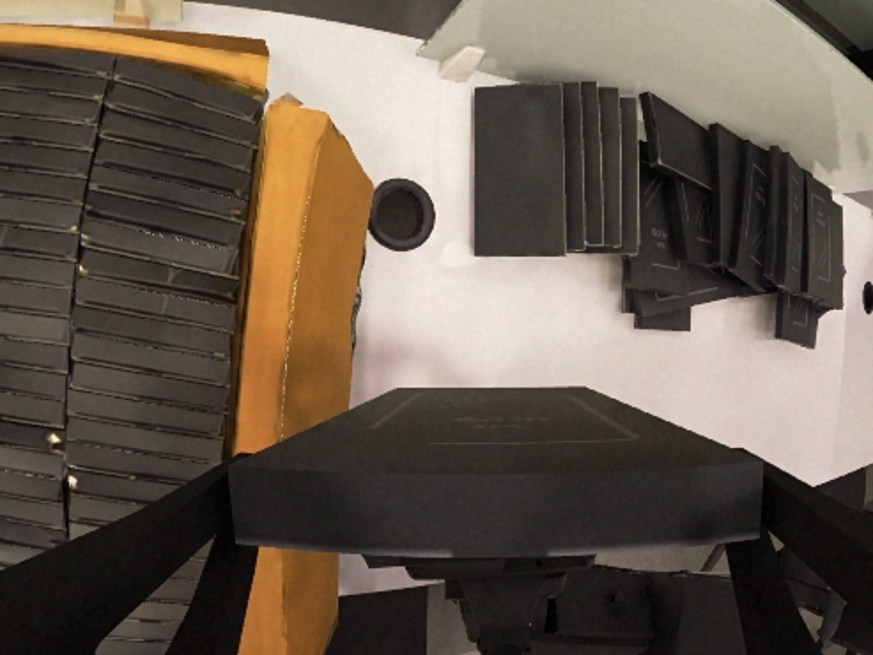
### How far forward until the jaws are level with the glass divider at (583, 11) (centimetres)? Round it. Answer in JSON.
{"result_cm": 42}

### How far forward until the jaws are level with the spot at (92, 347) (centimetres)? Round it. Answer in JSON.
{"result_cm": 13}

### How far forward until the jaws are level with the spot at (154, 84) (centimetres)? Round it. Answer in JSON.
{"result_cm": 20}

